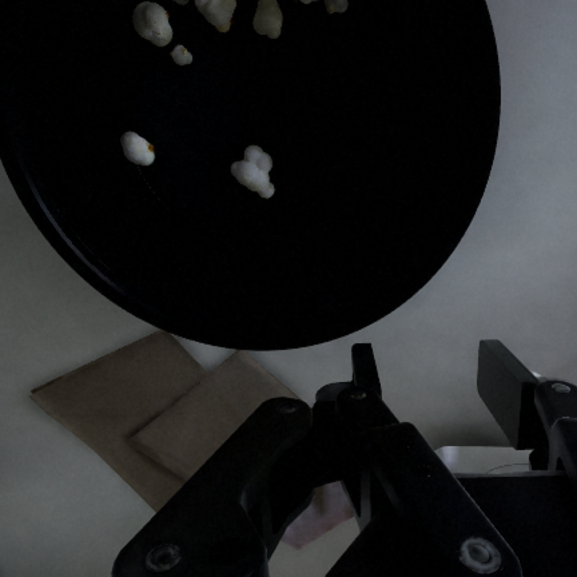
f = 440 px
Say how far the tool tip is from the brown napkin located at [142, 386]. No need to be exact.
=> 19 centimeters.
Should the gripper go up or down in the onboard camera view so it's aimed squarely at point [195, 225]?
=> Up.
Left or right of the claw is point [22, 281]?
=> Left.
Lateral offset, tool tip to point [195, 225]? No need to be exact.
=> Left: 10 centimeters.
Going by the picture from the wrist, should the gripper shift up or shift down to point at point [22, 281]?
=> Up.
